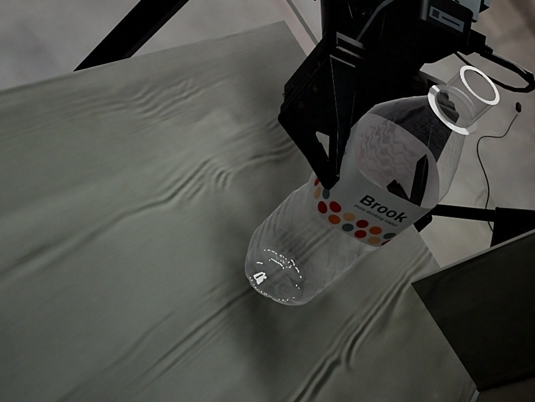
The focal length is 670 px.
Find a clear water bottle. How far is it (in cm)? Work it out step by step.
Position in the image: (389, 138)
Edge pixels: (343, 155), (412, 224)
Size in the image = √((412 − 343)² + (224 − 155)²) = 98 px
Actual size ≈ 6.0 cm
Depth = focal length × actual size ÷ size in the image = 670 × 6.0 ÷ 98 = 41.0 cm
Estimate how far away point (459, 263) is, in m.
0.678
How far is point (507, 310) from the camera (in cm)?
66.6
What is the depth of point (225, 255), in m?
0.544
